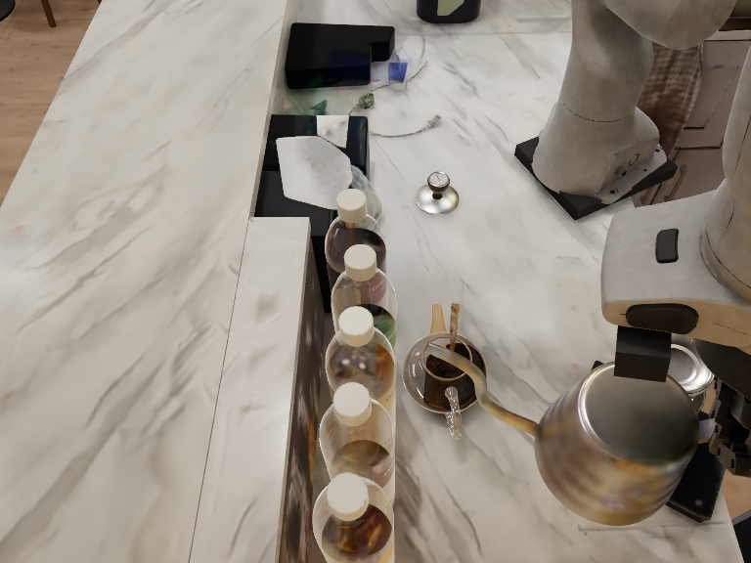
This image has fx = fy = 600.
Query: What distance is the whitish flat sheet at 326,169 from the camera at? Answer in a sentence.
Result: As far as I can tell, the whitish flat sheet at 326,169 is 79.4 cm from the camera.
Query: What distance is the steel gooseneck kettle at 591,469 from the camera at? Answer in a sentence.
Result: As far as I can tell, the steel gooseneck kettle at 591,469 is 44.2 cm from the camera.
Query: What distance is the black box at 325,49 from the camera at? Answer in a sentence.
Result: As far as I can tell, the black box at 325,49 is 117.3 cm from the camera.
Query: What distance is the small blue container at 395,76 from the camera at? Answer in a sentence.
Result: As far as I can tell, the small blue container at 395,76 is 115.1 cm from the camera.
